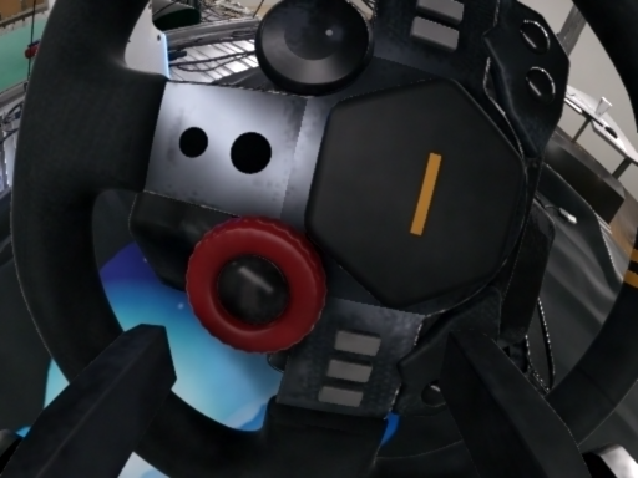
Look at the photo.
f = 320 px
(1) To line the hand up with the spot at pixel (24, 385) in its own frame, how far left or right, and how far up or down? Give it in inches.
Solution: The sideways and vertical offset from the gripper's axis to the spot at pixel (24, 385) is 7.9 inches to the left and 3.4 inches down.
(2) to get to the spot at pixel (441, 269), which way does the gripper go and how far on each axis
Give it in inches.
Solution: That's 1.5 inches to the right, 0.6 inches up and 0.8 inches forward.
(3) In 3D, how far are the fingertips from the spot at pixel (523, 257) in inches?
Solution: approx 6.1 inches
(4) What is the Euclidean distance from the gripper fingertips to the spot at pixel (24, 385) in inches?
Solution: I estimate 8.9 inches.
